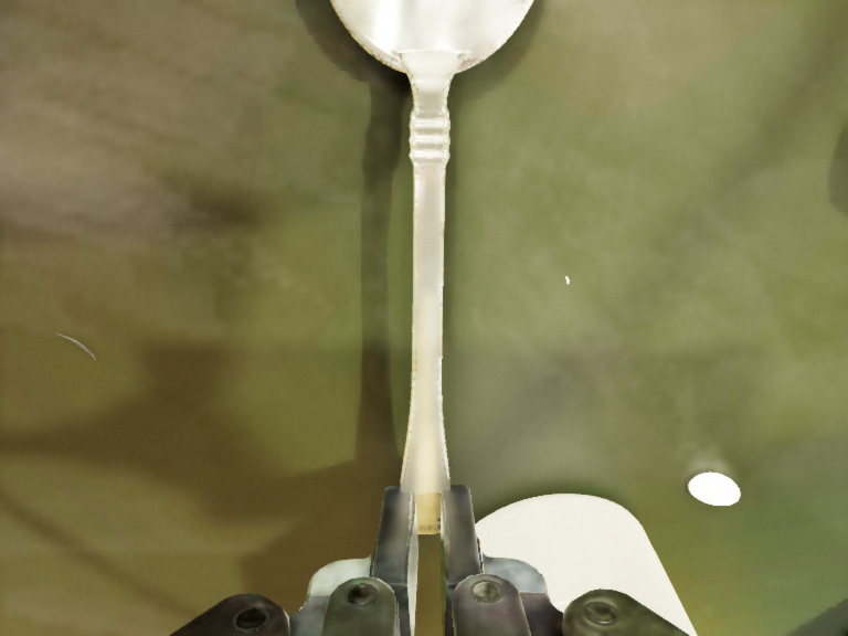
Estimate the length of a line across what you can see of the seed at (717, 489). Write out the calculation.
Actual span ≈ 1.5 cm
Edge pixels: (689, 489), (738, 489)
Span in pixels = 738 - 689 = 49 px
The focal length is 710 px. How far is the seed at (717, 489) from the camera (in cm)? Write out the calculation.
Depth = focal length * actual span / span in pixels = 710 * 1.5 / 49 = 21.7 cm
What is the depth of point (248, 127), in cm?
12.6
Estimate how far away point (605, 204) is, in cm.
14.4
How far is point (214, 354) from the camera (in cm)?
15.8
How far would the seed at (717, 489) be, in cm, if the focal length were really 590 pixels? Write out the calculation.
Depth = focal length * actual span / span in pixels = 590 * 1.5 / 49 = 18.1 cm
